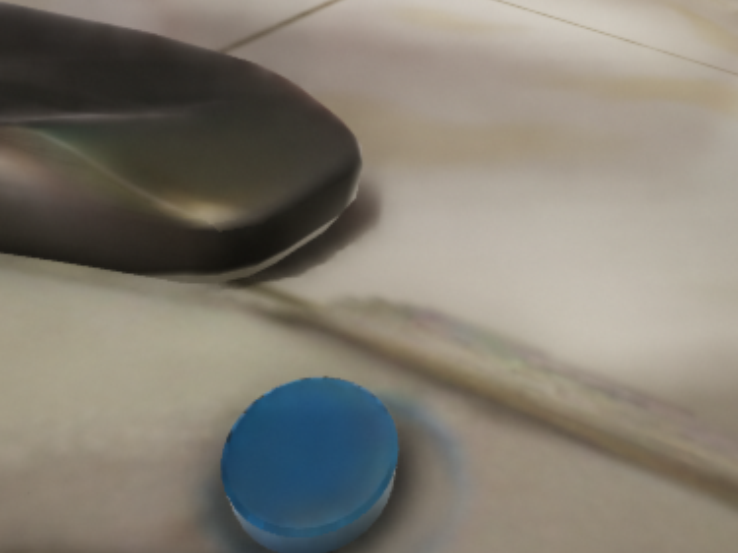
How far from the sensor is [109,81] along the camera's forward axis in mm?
139

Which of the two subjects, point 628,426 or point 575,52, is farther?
point 575,52

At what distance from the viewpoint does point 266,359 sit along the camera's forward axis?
0.112 m

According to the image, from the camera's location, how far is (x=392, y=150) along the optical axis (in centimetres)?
17.8

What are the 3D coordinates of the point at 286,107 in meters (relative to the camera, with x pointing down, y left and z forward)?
(-0.044, 0.019, 0.135)

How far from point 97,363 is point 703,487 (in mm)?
130

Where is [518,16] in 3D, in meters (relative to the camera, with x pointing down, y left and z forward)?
(-0.170, -0.101, 0.306)

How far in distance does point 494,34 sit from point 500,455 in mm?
261

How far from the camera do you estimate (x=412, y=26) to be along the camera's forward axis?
0.271 m

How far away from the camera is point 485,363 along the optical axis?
111 millimetres

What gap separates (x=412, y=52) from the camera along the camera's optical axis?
0.245 metres

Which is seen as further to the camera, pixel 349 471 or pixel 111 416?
pixel 111 416

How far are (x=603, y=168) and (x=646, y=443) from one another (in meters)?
0.122

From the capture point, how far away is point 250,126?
0.423 ft

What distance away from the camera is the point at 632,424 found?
0.325ft

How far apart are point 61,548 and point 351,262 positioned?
81mm

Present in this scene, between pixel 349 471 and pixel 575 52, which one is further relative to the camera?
pixel 575 52
